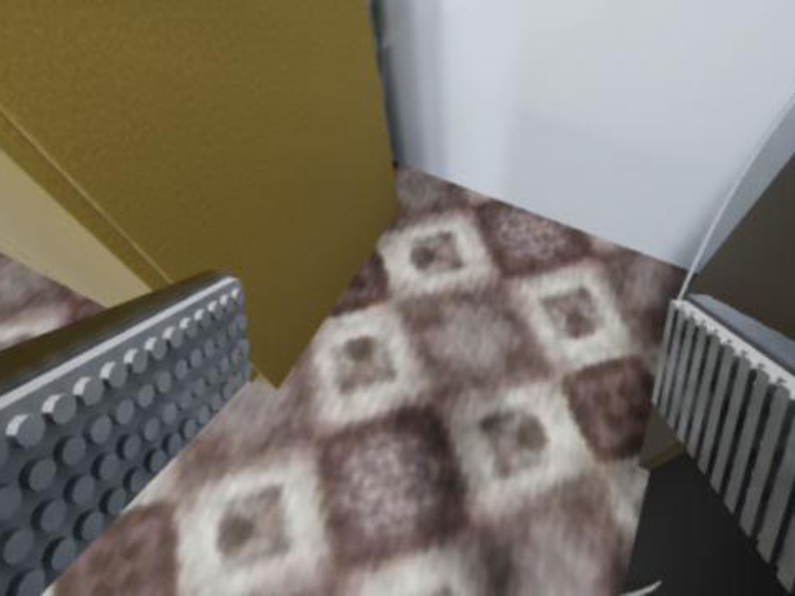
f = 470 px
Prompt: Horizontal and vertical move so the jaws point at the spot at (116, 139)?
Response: 28.7cm to the left, 4.3cm up

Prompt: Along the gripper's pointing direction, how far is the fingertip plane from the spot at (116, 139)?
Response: ~30.4cm

